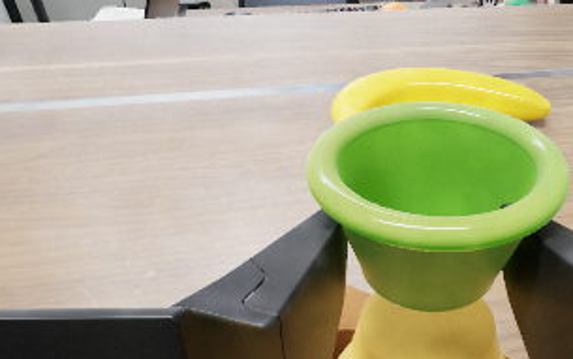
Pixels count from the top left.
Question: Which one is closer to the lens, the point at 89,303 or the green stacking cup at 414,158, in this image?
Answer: the green stacking cup at 414,158

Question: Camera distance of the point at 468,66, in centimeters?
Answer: approx. 46.1 centimeters

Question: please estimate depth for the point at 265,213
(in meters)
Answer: approx. 0.292 meters

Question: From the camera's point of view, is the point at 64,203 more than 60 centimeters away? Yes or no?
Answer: no

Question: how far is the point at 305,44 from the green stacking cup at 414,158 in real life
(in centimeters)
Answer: approx. 46.4 centimeters

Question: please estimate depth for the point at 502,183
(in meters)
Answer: approx. 0.104 meters

